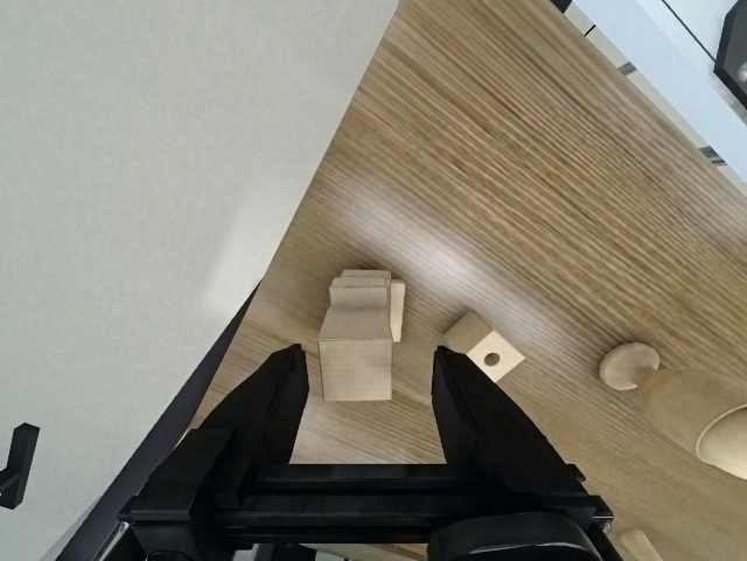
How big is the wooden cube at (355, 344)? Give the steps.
Physical size: about 4.1 cm
Edge pixels: (355, 306), (355, 400)
Size in the image = 400 - 306 = 94 px
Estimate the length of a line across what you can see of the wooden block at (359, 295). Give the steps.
Physical size: about 2.9 cm
Edge pixels: (330, 295), (388, 295)
Size in the image = 388 - 330 = 58 px
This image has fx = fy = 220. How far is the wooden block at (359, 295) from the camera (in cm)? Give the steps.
Depth = focal length * physical size / size in the image = 220 * 2.9 / 58 = 11.0 cm
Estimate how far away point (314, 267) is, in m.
0.148
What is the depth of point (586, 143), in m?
0.129
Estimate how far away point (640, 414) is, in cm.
19.2
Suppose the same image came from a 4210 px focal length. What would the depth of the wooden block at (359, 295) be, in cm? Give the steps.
Depth = focal length * physical size / size in the image = 4210 * 2.9 / 58 = 210.5 cm
